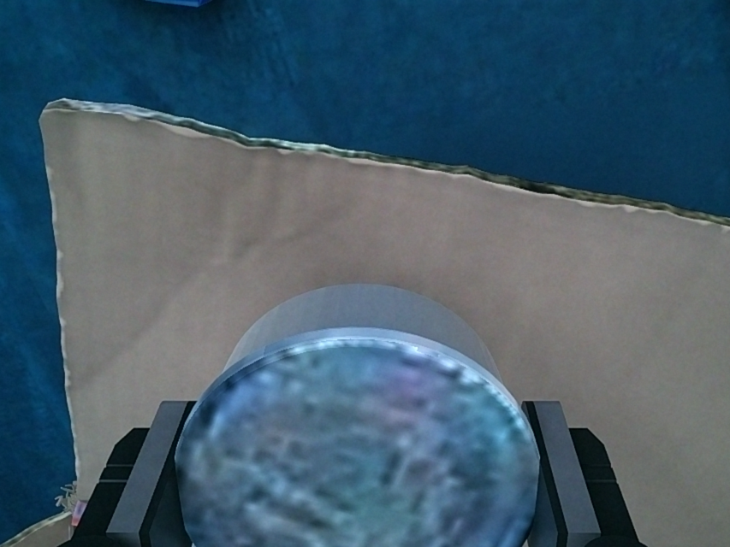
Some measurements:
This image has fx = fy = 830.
### From this vantage point, how far off is the spot at x=563, y=524 in centimeters? Round it. Don't use digits.
thirteen centimetres

### What is the Euclidean distance between the spot at x=563, y=524 and the spot at x=607, y=393 in centimeters? Round it. Don't use digits.
ten centimetres

### Report the depth value at the spot at x=482, y=427. I need it in centimeters. Round it. Don't use digits.
fourteen centimetres

### Distance of the spot at x=607, y=393 from the lens in centimeters? Round it. Don't use digits.
twenty-two centimetres

### I'd like the distance from the camera to the spot at x=692, y=410. I need it in centimeters. Round it. Don't use digits.
twenty-two centimetres

### checking depth order, the spot at x=614, y=41 or the spot at x=218, y=509 nearer the camera?
the spot at x=218, y=509

### How far away from the viewer does the spot at x=71, y=114 sit in centimeters? Round it. Don't use digits.
seventeen centimetres

